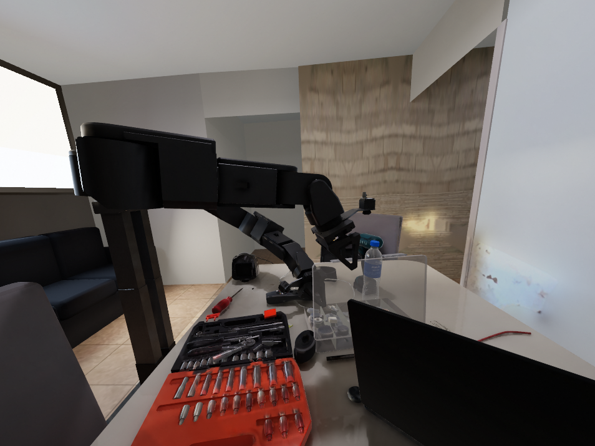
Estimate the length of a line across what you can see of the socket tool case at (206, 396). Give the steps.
Real size ≈ 26.8 cm
Edge pixels: (151, 406), (302, 381)
Size in the image = √((302 - 151)² + (406 - 381)²) = 153 px
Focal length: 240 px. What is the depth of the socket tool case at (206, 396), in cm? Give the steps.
Depth = focal length · real size / size in the image = 240 · 26.8 / 153 = 42.0 cm
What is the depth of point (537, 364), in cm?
19.3
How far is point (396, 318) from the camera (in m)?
0.276
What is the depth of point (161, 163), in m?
0.324
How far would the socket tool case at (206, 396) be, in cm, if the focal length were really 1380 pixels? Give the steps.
Depth = focal length · real size / size in the image = 1380 · 26.8 / 153 = 241.7 cm
